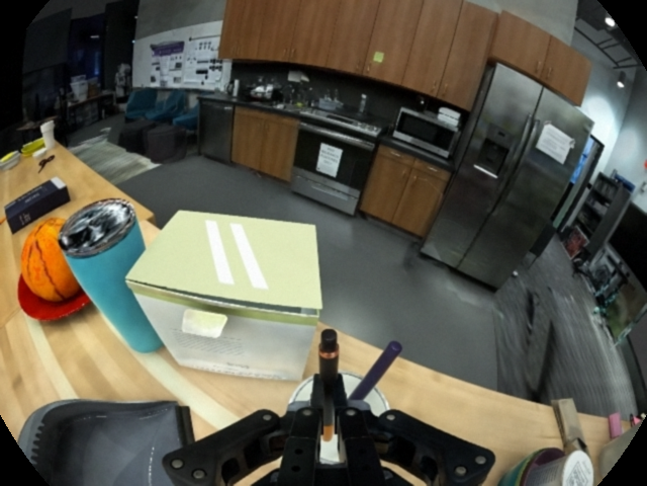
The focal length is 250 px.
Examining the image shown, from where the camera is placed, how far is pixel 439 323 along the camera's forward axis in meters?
1.636

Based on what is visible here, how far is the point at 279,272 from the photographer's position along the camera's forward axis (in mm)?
193

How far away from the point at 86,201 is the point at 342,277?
1.616m

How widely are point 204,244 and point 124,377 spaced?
0.715 ft

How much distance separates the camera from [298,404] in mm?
114

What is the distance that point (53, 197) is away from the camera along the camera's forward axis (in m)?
0.380

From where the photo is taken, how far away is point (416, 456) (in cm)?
7.7

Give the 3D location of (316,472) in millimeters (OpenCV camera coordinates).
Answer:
(-2, 83, 65)

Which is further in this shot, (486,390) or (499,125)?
(499,125)

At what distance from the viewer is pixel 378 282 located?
186.6 centimetres

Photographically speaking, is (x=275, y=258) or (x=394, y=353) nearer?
(x=394, y=353)

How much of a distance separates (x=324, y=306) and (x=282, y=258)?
1.424 meters

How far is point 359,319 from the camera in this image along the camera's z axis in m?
1.544

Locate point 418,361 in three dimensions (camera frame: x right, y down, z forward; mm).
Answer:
(576, 724, 1348)

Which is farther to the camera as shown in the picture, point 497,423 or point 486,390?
point 486,390

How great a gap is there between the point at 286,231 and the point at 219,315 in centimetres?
10.5

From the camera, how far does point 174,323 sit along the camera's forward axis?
0.626 feet

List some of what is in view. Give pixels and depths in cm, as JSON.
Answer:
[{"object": "lidded box", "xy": [224, 264], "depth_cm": 18.7}, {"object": "dark marker", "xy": [379, 368], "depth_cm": 15.9}]
